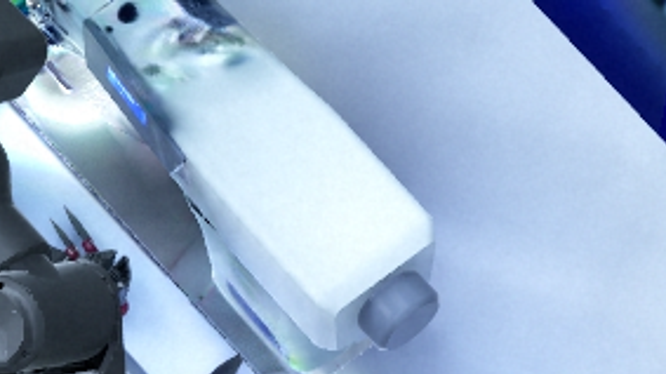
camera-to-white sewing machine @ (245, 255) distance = 14 feet.
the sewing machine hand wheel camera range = 14 feet.
